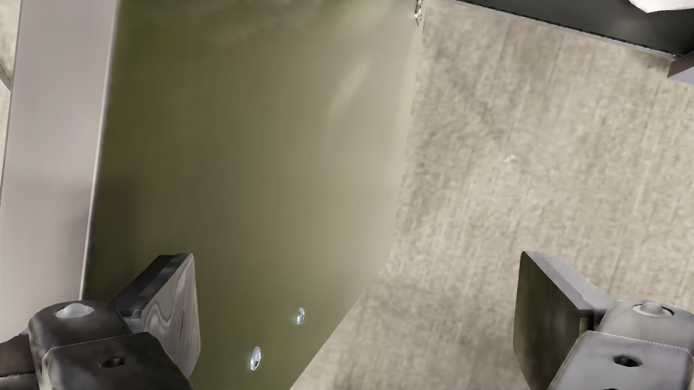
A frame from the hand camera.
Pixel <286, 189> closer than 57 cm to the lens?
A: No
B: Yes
B: Yes
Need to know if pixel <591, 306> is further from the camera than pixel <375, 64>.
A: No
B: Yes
A: No
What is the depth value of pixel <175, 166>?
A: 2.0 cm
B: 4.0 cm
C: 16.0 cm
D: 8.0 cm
C: 16.0 cm
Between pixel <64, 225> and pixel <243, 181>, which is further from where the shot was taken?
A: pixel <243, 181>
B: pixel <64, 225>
A: pixel <243, 181>
